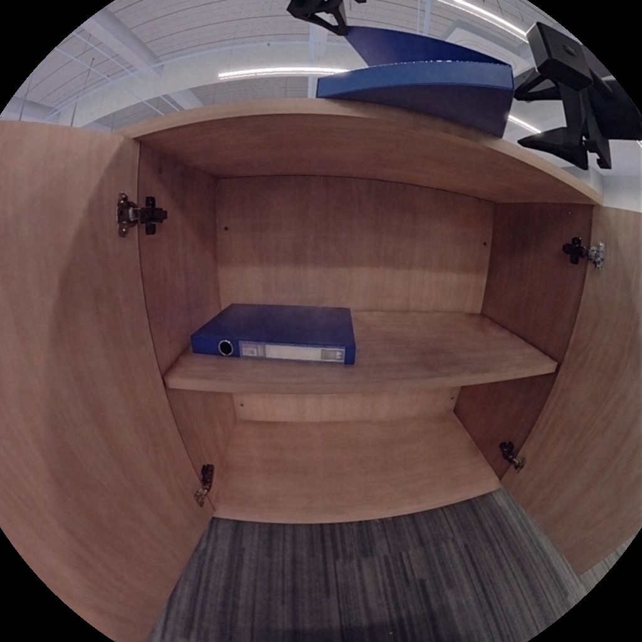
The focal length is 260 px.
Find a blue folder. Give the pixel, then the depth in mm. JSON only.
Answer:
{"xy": [393, 76], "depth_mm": 193}

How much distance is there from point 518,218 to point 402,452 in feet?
2.694

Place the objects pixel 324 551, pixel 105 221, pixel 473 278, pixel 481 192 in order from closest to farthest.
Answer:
1. pixel 105 221
2. pixel 324 551
3. pixel 481 192
4. pixel 473 278

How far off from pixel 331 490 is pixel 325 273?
2.039 feet

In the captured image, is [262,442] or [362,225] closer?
[362,225]

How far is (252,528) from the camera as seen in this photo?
53.9 centimetres

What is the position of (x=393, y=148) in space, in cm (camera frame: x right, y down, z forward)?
(12.2, -29.1, 36.5)

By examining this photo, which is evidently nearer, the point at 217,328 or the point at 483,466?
the point at 217,328

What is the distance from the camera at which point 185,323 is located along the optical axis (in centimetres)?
50.7

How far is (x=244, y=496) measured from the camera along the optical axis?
0.594 meters

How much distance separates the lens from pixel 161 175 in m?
0.346

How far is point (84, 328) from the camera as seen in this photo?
22.8 cm

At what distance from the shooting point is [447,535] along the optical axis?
0.493m

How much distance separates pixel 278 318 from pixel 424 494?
0.641 meters

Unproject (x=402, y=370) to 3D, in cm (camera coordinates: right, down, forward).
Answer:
(14.7, 9.0, 45.4)

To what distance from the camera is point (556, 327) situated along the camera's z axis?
466mm

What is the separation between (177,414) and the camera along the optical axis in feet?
1.463

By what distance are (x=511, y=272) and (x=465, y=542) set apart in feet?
2.594

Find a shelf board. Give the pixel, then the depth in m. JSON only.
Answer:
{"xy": [394, 357], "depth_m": 0.503}
